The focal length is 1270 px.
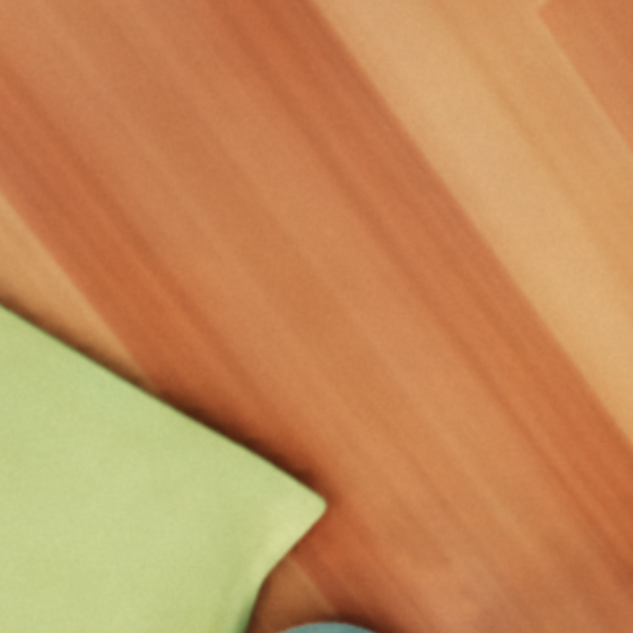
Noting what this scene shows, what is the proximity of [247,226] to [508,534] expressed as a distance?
72 millimetres

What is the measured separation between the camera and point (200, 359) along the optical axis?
0.714ft

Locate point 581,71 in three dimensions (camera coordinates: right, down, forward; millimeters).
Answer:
(44, -40, 220)

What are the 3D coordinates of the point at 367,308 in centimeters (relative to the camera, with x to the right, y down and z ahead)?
(0.9, -0.1, 22.0)

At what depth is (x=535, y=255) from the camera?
22.3cm

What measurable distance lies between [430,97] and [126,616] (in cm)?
10.2

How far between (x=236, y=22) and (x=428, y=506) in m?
0.089

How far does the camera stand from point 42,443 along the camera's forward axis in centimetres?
21.1

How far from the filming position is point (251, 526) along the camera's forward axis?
21.8cm

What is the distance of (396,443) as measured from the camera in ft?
0.736

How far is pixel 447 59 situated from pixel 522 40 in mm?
13

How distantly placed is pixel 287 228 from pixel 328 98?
0.022 metres

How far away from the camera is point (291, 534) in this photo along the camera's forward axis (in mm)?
219

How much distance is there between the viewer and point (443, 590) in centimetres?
22.9

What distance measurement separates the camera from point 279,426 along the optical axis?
22.1 centimetres

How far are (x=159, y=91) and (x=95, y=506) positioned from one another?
0.071 metres

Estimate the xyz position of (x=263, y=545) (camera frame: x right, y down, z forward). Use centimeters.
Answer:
(-0.9, 4.0, 21.9)

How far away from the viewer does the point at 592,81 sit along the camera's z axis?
0.220 meters
